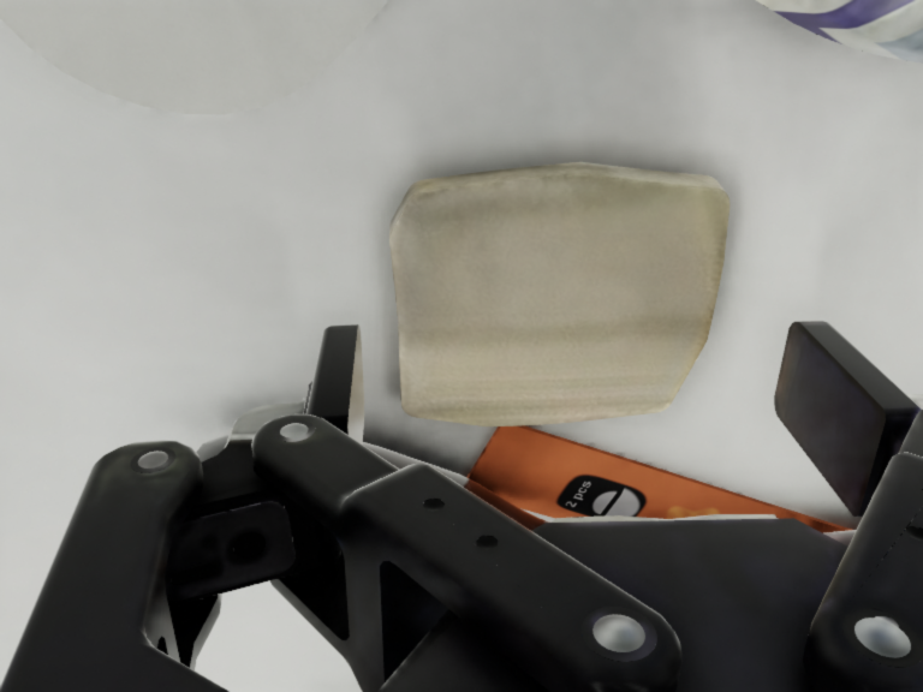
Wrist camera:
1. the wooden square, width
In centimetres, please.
Around 7.1 cm
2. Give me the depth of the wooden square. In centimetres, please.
Around 16.9 cm
